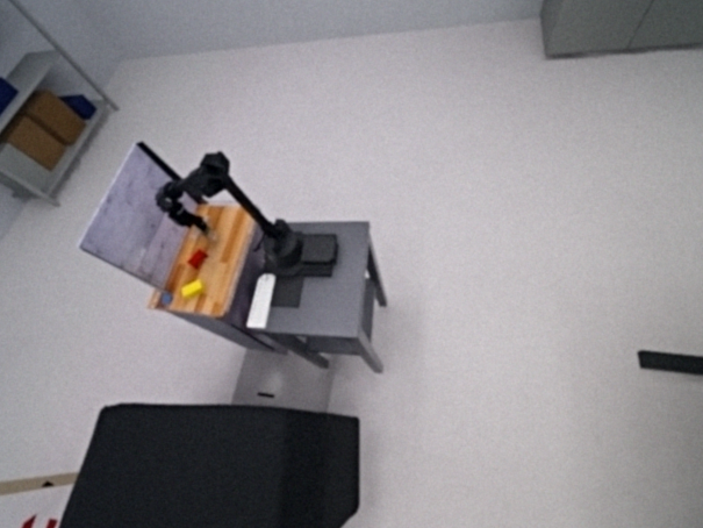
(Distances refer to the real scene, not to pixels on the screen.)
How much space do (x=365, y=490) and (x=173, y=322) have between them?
1.30 meters

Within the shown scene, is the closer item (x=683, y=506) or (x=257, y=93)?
(x=683, y=506)

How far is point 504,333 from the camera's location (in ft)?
4.98

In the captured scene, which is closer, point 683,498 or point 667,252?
point 683,498

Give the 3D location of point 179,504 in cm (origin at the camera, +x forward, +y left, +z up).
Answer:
(71.6, 36.8, -51.3)

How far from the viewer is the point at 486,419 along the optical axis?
4.551 feet

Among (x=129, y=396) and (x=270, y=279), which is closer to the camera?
(x=270, y=279)

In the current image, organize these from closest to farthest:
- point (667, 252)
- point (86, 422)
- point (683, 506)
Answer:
point (683, 506)
point (667, 252)
point (86, 422)

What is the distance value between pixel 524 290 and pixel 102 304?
2.35 meters

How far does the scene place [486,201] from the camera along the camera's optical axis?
5.989 feet

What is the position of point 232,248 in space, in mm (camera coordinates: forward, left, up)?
(1130, 401, 54)

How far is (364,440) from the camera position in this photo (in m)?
1.44

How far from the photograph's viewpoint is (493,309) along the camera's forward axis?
1.57m

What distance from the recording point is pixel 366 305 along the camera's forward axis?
135.2 centimetres

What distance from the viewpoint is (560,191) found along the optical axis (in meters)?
1.77

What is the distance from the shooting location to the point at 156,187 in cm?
105.5

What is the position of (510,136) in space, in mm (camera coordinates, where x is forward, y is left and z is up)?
(1984, -940, 752)

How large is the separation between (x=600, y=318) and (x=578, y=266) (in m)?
0.25

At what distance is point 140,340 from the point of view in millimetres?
1850

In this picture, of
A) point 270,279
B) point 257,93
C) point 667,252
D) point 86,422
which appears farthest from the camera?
point 257,93

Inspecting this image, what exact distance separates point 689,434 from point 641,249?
0.77m

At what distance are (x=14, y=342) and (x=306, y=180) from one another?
6.602 ft

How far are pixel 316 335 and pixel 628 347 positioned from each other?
4.413 ft
